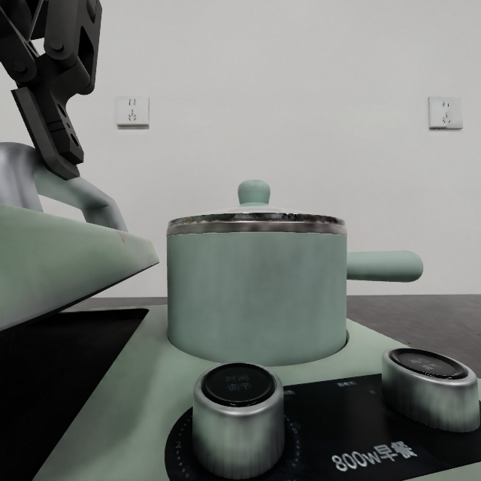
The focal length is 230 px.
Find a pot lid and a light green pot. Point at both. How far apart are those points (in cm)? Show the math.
Pot lid: pixel (250, 201), depth ≈ 20.6 cm
Light green pot: pixel (252, 275), depth ≈ 13.9 cm
Gap in the image plane ≈ 5.5 cm
Depth gap = 20.6 − 13.9 = 6.7 cm
Distance = √(gap in the image plane² + depth gap²) = √(5.5² + 6.7²) = 8.7 cm
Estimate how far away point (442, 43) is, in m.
0.662
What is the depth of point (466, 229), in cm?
64.7
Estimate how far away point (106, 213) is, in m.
0.188
